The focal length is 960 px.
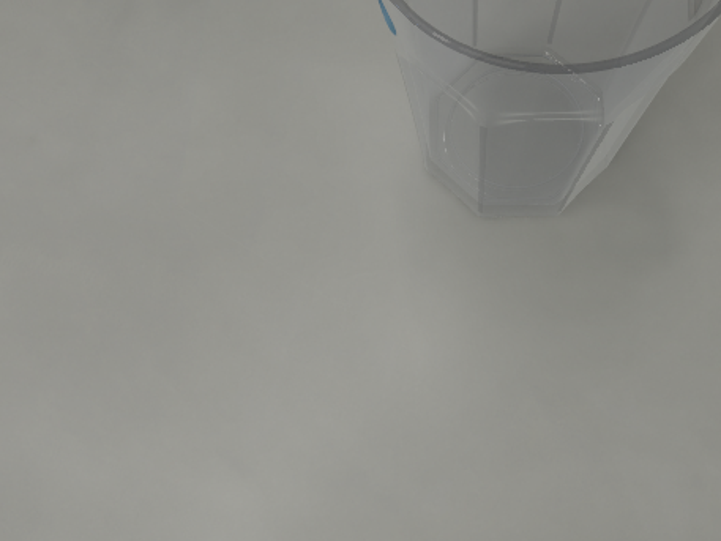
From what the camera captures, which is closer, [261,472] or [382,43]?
[261,472]

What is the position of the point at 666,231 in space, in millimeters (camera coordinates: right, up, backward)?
(108, 14, -346)

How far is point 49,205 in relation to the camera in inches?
14.50

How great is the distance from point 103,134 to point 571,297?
19.0 cm

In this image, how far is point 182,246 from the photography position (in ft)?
1.180

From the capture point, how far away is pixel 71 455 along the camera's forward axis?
34.3cm

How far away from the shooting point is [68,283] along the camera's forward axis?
360 mm

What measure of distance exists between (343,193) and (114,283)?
0.093 m

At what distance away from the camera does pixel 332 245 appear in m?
0.355

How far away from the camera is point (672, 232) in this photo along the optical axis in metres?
0.346

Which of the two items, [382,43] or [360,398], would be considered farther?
[382,43]

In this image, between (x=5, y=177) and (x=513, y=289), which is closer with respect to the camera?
(x=513, y=289)

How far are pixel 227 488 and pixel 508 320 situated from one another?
0.114 metres

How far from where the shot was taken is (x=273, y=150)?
36.7 centimetres

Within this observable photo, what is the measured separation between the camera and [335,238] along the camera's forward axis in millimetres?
356

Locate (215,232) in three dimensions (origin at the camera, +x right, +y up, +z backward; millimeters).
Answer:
(-55, 14, -360)

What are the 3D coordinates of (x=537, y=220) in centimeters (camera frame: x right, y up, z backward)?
(6.4, 1.8, -35.1)

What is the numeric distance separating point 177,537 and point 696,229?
0.690ft

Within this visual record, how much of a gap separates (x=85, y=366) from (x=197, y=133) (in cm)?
9.9

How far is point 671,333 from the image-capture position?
0.337m

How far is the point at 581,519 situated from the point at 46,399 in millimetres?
191
